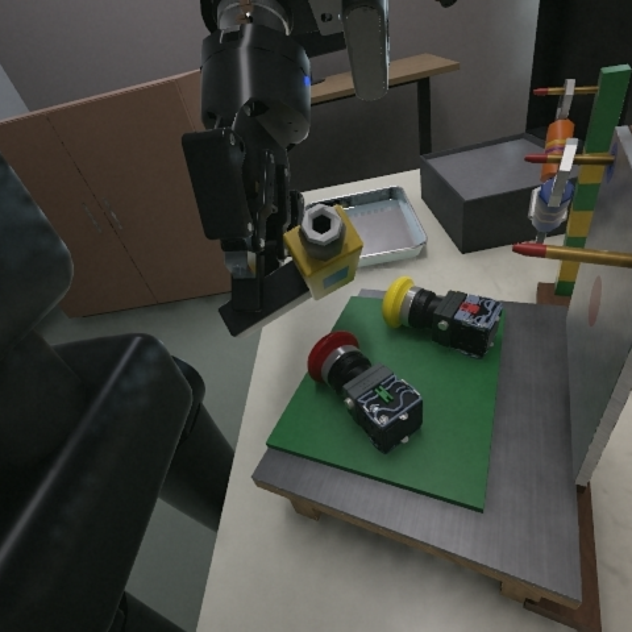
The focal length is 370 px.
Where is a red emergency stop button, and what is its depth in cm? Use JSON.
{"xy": [387, 424], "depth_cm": 19.5}
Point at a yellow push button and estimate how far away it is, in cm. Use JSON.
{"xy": [412, 303], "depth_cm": 26.8}
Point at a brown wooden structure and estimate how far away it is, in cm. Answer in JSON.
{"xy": [526, 554], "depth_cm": 16.8}
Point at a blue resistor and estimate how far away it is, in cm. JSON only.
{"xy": [557, 199], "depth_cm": 18.4}
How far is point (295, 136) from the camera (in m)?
0.266
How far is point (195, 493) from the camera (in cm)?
50.5
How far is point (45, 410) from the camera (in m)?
0.273
